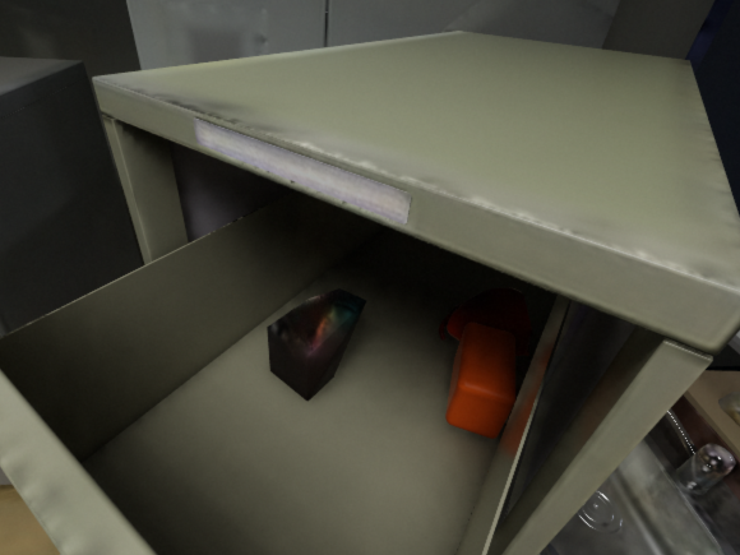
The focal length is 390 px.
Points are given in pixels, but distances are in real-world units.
The direct distance between the spot at column 283, row 550 and the spot at column 246, row 244 works out to 29.0 cm.
For the dark pouch located at column 322, row 342 versus the spot at column 527, row 140, closer to the camera is the spot at column 527, row 140.
In the real scene, the spot at column 628, row 313 and the spot at column 527, row 140 are separated by 12.1 cm, point to point.
